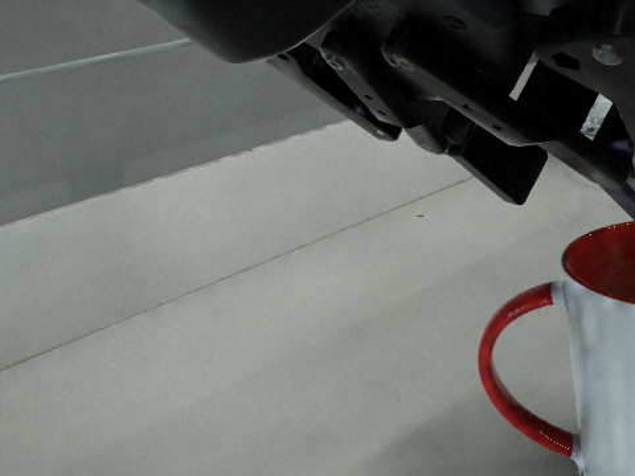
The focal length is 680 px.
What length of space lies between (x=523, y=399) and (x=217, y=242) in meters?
0.310

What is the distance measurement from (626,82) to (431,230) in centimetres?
51.4

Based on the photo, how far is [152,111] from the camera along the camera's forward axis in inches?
21.53

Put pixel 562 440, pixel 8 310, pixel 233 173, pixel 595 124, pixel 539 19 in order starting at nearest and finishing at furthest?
pixel 539 19 < pixel 562 440 < pixel 8 310 < pixel 233 173 < pixel 595 124

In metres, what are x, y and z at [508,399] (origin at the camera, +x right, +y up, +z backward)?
(0.085, -0.072, -0.301)

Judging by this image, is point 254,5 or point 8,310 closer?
point 254,5

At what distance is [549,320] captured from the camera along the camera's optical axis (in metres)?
0.442

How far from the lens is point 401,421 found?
37.2cm

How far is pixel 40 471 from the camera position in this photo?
38.7 centimetres

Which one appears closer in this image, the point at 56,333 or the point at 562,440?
the point at 562,440

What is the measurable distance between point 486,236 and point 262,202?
20.0 centimetres

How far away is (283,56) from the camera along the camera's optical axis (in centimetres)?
20.7

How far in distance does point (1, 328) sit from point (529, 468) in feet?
1.260

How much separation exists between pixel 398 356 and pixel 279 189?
9.24 inches

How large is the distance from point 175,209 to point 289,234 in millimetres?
115

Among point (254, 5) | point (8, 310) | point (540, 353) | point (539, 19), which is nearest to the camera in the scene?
point (254, 5)

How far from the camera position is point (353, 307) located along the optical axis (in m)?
0.509

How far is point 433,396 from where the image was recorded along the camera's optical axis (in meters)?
0.388

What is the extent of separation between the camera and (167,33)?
541mm

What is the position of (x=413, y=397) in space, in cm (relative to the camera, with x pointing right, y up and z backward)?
(5.5, -9.2, -39.0)

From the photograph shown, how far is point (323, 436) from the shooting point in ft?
1.216

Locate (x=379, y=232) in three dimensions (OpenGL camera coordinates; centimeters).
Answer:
(5.9, 0.6, -64.7)

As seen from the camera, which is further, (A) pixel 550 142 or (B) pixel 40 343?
(B) pixel 40 343
